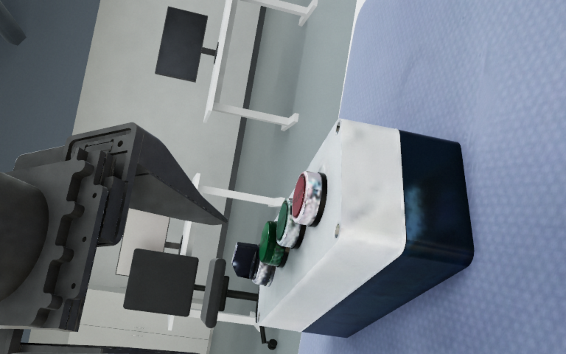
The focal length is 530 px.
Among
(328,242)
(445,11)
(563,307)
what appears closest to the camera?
(563,307)

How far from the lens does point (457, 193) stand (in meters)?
0.27

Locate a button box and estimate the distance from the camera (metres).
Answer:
(388, 195), 0.255 metres

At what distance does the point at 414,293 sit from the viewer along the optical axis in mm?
294

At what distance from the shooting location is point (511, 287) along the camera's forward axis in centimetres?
22.2

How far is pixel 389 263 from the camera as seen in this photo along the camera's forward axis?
0.26 metres

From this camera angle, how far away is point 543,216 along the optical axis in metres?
0.21

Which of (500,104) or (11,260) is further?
(500,104)

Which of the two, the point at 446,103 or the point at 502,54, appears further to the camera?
the point at 446,103

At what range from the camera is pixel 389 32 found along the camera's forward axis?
0.42 meters

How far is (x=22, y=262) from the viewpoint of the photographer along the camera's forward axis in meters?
0.22

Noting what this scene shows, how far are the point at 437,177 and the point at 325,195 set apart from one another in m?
0.06

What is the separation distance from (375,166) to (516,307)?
8.9 centimetres

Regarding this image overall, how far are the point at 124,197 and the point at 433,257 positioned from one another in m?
0.15

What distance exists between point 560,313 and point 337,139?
12.7 cm

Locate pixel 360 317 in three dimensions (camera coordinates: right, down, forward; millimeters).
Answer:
(50, 90, 341)

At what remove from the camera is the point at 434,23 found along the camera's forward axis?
343mm

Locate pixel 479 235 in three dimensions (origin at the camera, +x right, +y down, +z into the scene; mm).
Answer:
(93, 28, 252)
